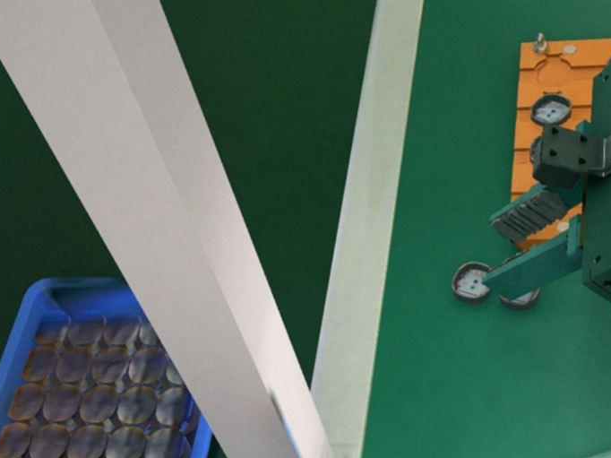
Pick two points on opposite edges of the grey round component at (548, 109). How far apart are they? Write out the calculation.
Real size ≈ 2.8 cm
Edges: (530, 109), (571, 109)
Apparent size = 571 − 530 = 41 px
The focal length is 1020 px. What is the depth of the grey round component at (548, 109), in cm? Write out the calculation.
Distance from the camera = focal length × real size / apparent size = 1020 × 2.8 / 41 = 69.7 cm
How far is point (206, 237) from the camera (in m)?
0.357
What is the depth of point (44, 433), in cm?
68.6
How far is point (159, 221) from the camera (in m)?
0.345
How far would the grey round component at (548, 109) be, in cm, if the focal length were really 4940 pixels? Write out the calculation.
Distance from the camera = focal length × real size / apparent size = 4940 × 2.8 / 41 = 337.4 cm
